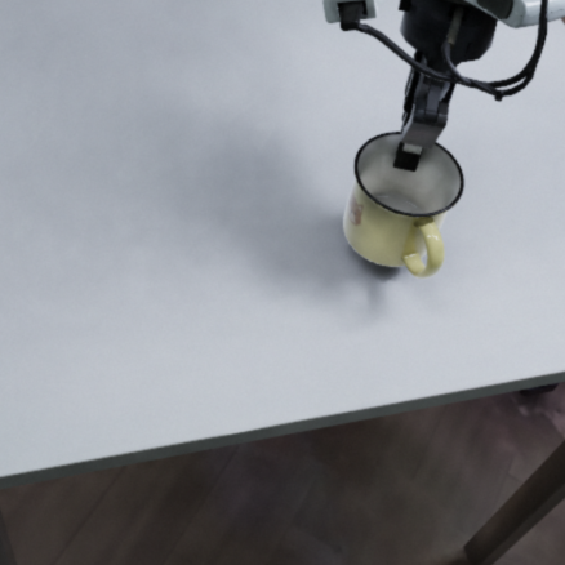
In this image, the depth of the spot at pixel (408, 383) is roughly 29.3 inches.
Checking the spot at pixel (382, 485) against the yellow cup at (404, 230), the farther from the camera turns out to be the spot at pixel (382, 485).
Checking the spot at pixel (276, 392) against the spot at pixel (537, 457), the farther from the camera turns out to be the spot at pixel (537, 457).
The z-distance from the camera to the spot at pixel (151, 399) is 27.5 inches.
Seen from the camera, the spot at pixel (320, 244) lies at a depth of 32.2 inches.
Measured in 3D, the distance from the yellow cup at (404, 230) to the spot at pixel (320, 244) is 4.2 inches.
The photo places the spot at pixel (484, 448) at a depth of 61.2 inches.
